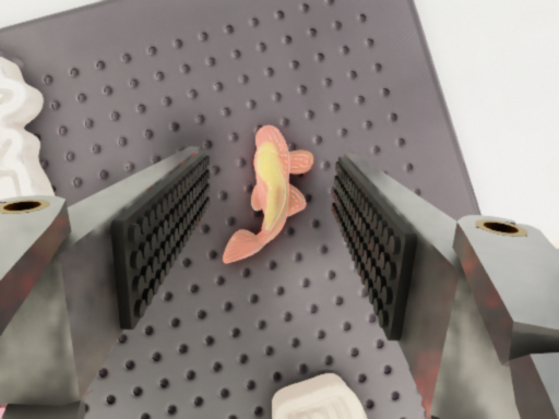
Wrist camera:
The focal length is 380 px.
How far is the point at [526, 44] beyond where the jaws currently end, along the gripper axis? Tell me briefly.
Around 82 mm forward.
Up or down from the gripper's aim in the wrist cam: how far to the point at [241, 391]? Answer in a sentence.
Shift 107 mm down to line up.
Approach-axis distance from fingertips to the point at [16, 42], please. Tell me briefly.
Approx. 70 mm.
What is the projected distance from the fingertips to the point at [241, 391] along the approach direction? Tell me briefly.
Something like 17 mm.
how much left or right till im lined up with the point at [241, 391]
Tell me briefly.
About 15 mm left, I think.
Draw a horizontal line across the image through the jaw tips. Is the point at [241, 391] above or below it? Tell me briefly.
The point at [241, 391] appears below the jaw tips in the image.
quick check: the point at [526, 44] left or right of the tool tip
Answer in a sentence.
Pretty sure it's right.
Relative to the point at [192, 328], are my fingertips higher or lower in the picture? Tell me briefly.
In the picture, the fingertips appear higher than the point at [192, 328].
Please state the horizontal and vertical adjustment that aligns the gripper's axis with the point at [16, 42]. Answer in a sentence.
Move the gripper 124 mm left and 52 mm up.
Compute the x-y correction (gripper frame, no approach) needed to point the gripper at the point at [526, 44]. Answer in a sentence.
It's 129 mm right and 52 mm up.
